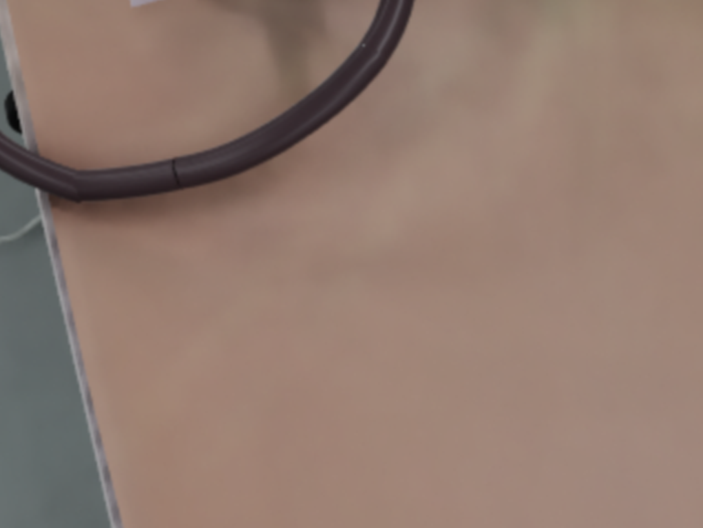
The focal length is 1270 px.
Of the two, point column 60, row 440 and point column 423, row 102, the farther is point column 60, row 440.
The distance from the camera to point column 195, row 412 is 37.9 cm.
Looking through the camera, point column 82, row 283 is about 39.2 cm away.
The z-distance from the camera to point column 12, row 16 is 43.5 cm.
